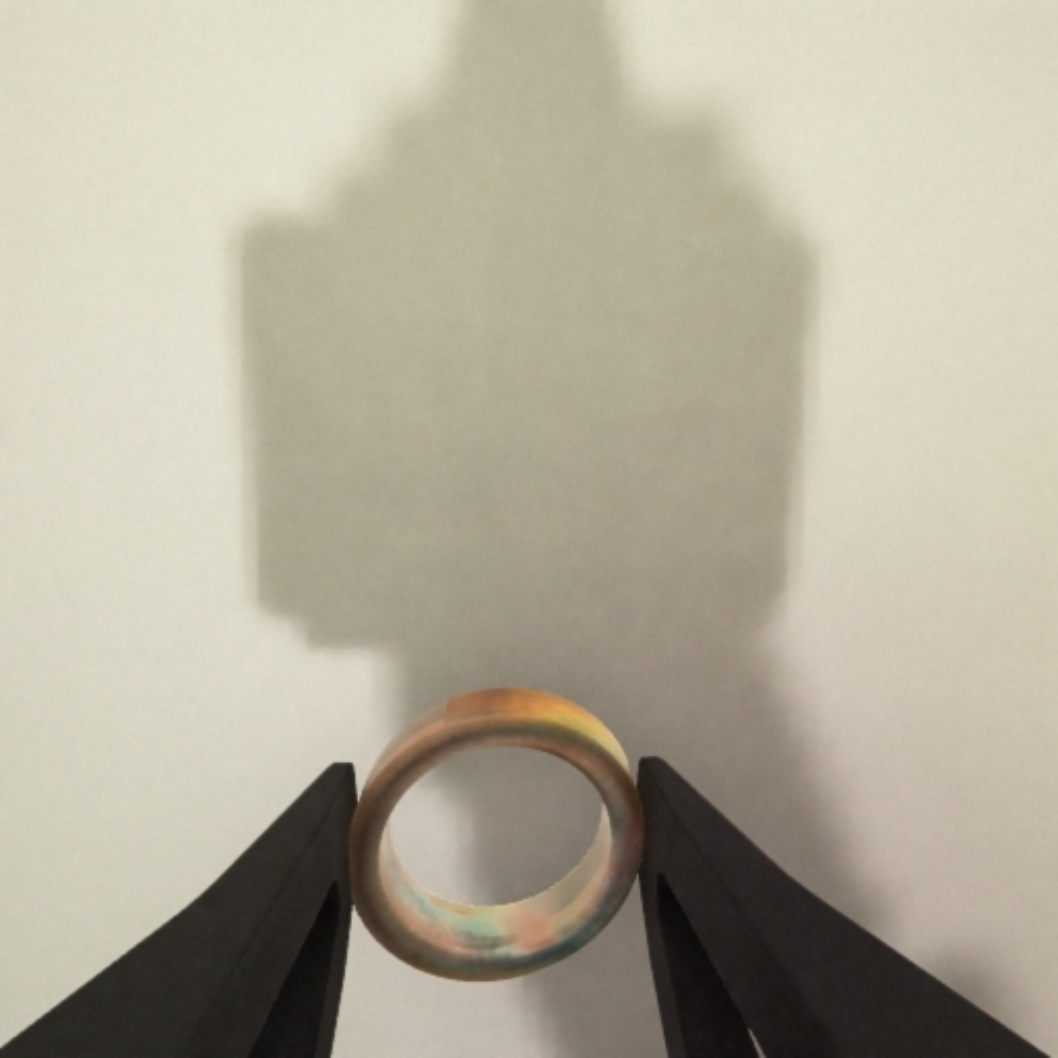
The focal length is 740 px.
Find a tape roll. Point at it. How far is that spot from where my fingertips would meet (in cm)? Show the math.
Where the fingertips would meet: pixel (497, 793), depth ≈ 10.5 cm
Tape roll: pixel (525, 939), depth ≈ 10.3 cm
Ahead = object depth − fingertip depth = 10.3 − 10.5 = -0.2 cm
Right of the fingertips ≈ 0.4 cm
Down from the fingertips ≈ 2.0 cm
Total distance = √(ahead² + right² + down²) = √((-0.2)² + 0.4² + 2.0²) = 2.0 cm
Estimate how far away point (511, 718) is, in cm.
9.5
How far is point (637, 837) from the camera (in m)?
0.100
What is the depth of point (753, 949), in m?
0.062
